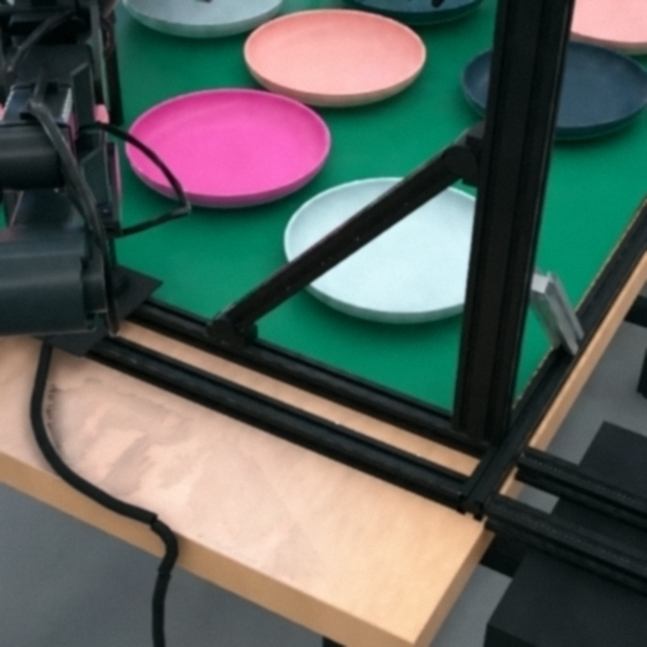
Work out how far the salmon pink plate @ (x=305, y=62) is from the camera's viewpoint. Reply in plain English.

The estimated depth of the salmon pink plate @ (x=305, y=62) from the camera is 137 cm.

Give me the range from the camera to pixel (x=236, y=321). Reply in plain English.

Pixel (x=236, y=321) has a depth from the camera of 97 cm.

Estimate how far from the lens the magenta plate @ (x=229, y=171) is. Reply in plain English.

The estimated depth of the magenta plate @ (x=229, y=171) from the camera is 119 cm.

Depth to pixel (x=439, y=30), please. Reply in plain English.

The distance between the camera and pixel (x=439, y=30) comes out to 145 cm.

Please tell me the depth of pixel (x=237, y=206) as seen from the camera. Reply in plain English.

Measured from the camera, pixel (x=237, y=206) is 113 cm away.

Does pixel (x=454, y=634) lie farther from the camera than pixel (x=147, y=534)?

Yes.

